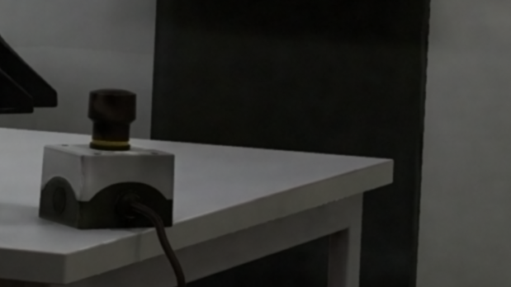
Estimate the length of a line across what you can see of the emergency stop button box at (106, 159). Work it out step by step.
Real size ≈ 10.9 cm
Edge pixels: (105, 229), (109, 88)
Apparent size = √((109 − 105)² + (229 − 88)²) = 141 px
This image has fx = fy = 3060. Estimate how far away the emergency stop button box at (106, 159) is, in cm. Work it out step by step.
Depth = focal length × real size / apparent size = 3060 × 10.9 / 141 = 236.6 cm
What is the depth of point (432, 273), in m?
3.20
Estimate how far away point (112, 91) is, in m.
2.36
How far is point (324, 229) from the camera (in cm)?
282.3
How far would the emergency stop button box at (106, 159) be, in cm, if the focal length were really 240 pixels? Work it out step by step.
Depth = focal length × real size / apparent size = 240 × 10.9 / 141 = 18.6 cm
